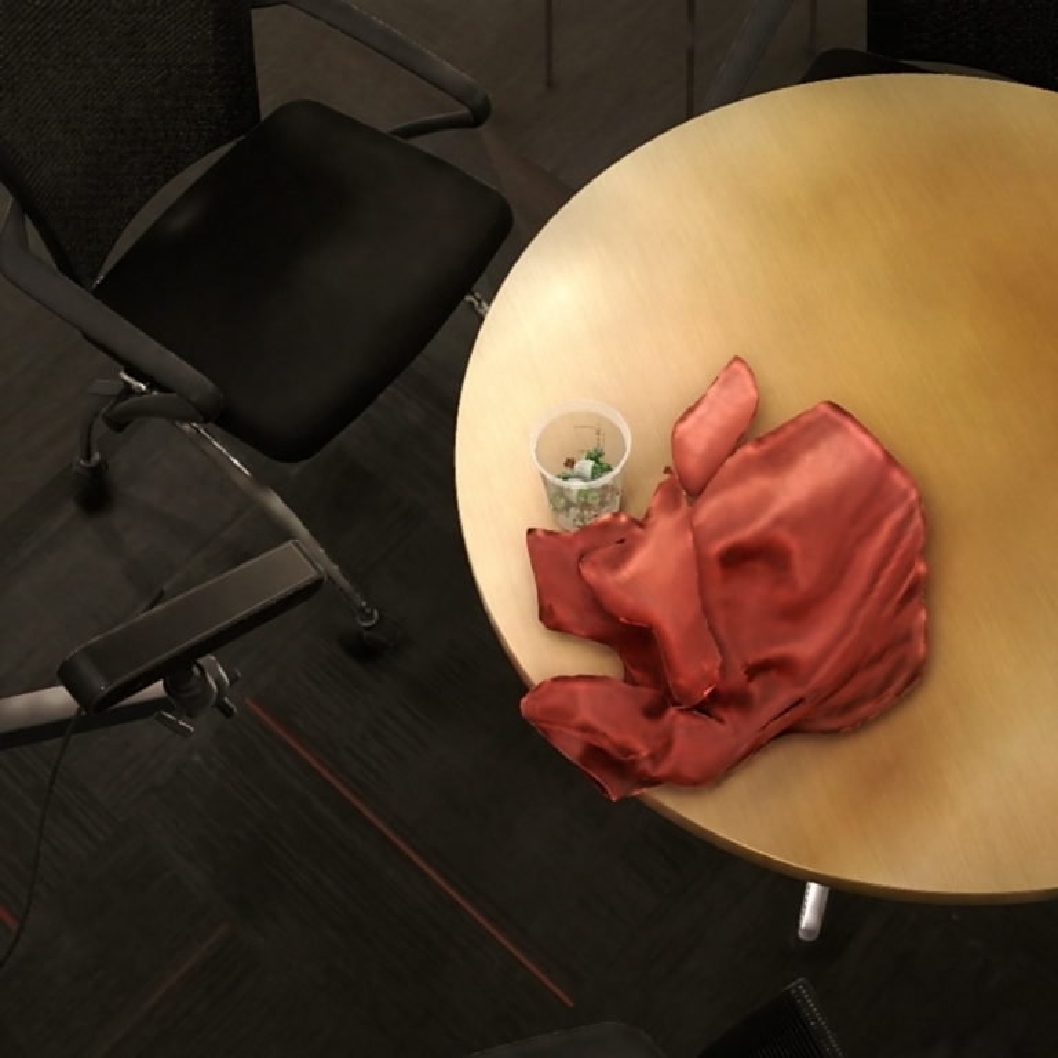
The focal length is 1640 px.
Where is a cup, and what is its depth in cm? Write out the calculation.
Position in the image: (588, 429)
Opposite edges: (541, 477), (630, 443)
Size in the image = √((630 − 541)² + (477 − 443)²) = 95 px
True size ≈ 8.7 cm
Depth = focal length × true size ÷ size in the image = 1640 × 8.7 ÷ 95 = 150.2 cm
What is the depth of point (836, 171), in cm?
176.3
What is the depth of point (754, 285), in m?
1.696
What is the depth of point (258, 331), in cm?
201.8
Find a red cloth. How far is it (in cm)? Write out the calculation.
Position in the image: (721, 674)
Opposite edges: (555, 745), (897, 460)
Size in the image = √((897 − 555)² + (745 − 460)²) = 445 px
True size ≈ 41.9 cm
Depth = focal length × true size ÷ size in the image = 1640 × 41.9 ÷ 445 = 154.4 cm
